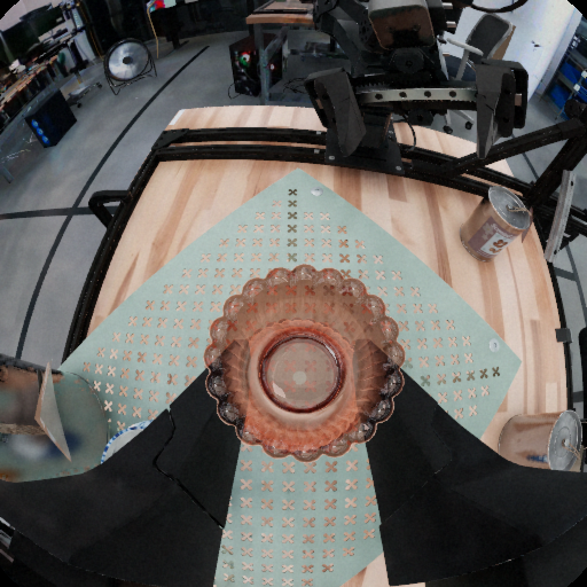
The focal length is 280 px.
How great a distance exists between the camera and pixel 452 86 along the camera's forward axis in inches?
5.57

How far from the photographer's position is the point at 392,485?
0.050 metres

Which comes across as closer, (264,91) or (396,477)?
(396,477)

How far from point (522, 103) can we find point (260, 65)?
1.734 metres

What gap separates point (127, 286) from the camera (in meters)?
0.333

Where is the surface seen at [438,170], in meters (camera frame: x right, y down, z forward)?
(0.240, -0.204, 0.383)

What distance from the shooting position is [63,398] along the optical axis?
0.336ft

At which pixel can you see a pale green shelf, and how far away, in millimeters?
(487,352), 149 millimeters

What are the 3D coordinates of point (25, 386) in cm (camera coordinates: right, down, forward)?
(-12.2, 4.3, 7.9)

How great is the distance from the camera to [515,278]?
342 millimetres

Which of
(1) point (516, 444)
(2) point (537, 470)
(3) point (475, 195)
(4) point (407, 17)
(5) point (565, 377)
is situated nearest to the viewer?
(2) point (537, 470)

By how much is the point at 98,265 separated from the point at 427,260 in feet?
1.516

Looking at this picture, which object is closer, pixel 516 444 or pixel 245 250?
pixel 245 250

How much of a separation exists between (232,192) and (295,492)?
1.273ft

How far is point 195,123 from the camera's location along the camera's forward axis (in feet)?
1.565

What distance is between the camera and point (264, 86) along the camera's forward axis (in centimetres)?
142.0

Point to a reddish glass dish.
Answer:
[288,358]

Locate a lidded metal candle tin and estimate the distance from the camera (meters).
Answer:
[492,241], 0.308 meters

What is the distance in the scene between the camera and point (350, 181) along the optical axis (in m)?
0.403

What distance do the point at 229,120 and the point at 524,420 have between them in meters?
0.696
